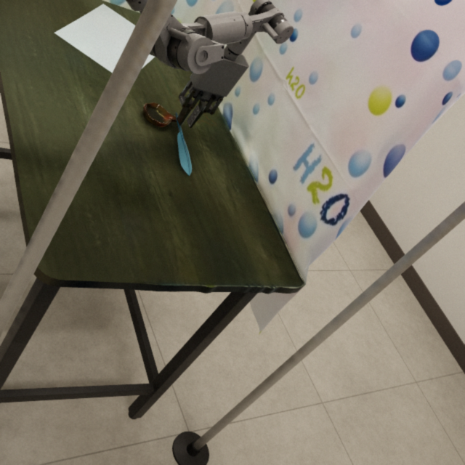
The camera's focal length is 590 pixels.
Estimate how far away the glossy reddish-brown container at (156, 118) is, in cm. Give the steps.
Physical size ≈ 7.3 cm
Edge pixels: (143, 105), (168, 123)
Size in the image = √((168 − 143)² + (123 − 105)²) = 31 px
Distance = focal length × physical size / size in the image = 590 × 7.3 / 31 = 138.9 cm
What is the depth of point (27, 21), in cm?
142.7
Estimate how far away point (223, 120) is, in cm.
161.2
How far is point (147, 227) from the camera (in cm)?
117.1
